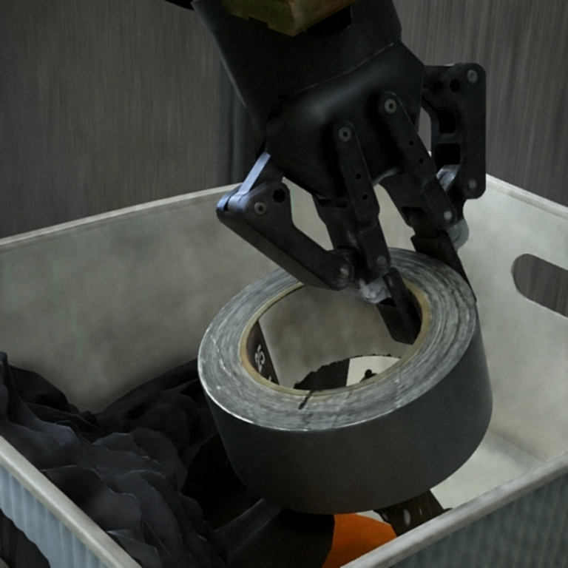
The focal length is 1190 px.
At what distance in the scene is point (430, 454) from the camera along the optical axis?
0.48 metres

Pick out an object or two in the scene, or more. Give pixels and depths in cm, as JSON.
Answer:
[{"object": "tape", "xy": [254, 364], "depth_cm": 52.2}]

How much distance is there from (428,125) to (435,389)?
0.70 m

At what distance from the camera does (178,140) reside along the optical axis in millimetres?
2323

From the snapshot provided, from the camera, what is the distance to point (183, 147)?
7.635ft

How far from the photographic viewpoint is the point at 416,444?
0.47m

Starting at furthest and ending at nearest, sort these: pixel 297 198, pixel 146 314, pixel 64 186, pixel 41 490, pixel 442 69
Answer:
pixel 64 186
pixel 297 198
pixel 146 314
pixel 442 69
pixel 41 490

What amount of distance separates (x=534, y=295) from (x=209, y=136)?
1330mm

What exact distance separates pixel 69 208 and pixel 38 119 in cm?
19.5

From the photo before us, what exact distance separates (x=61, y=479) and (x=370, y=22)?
0.21 m

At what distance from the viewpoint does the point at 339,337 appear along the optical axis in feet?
1.83

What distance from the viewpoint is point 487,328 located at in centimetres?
75.1

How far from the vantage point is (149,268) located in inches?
25.78

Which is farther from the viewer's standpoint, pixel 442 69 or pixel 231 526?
pixel 231 526

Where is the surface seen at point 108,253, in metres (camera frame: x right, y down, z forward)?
(-0.093, -0.016, 0.633)

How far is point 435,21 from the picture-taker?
3.583 ft

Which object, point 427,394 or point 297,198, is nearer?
point 427,394

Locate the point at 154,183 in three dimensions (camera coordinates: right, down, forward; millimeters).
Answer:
(-259, -201, 2376)
